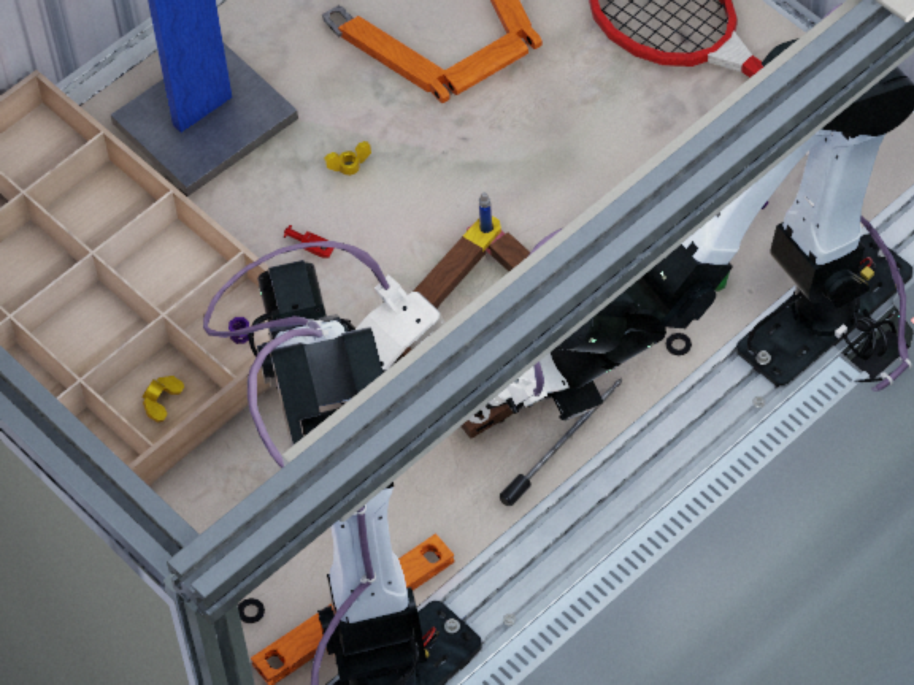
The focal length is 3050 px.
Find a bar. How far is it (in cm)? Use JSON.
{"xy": [300, 641], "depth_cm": 289.1}
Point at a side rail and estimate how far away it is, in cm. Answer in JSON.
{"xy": [456, 257], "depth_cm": 312.5}
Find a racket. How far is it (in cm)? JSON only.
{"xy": [725, 53], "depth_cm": 327.9}
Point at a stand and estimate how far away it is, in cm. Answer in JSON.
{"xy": [186, 127], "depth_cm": 322.1}
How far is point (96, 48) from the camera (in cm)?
330.6
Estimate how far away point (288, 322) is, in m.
2.748
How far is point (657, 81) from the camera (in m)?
3.280
